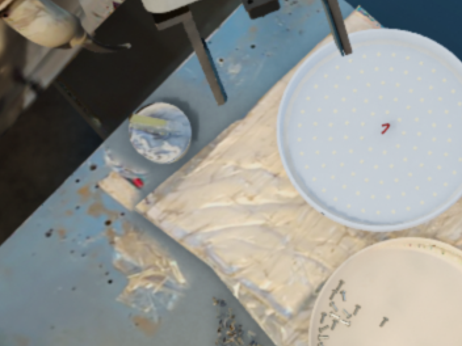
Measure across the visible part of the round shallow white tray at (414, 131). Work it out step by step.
True size ≈ 17.5 cm
Edges: (381, 29), (381, 231)
Size in the image = 231 − 29 = 202 px
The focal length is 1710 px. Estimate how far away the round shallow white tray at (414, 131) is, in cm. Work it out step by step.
Distance = focal length × true size ÷ size in the image = 1710 × 17.5 ÷ 202 = 148.1 cm
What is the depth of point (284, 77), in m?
1.475
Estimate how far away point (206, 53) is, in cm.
129.5
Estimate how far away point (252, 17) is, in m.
1.243
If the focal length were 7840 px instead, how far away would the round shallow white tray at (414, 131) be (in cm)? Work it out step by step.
Distance = focal length × true size ÷ size in the image = 7840 × 17.5 ÷ 202 = 679.2 cm
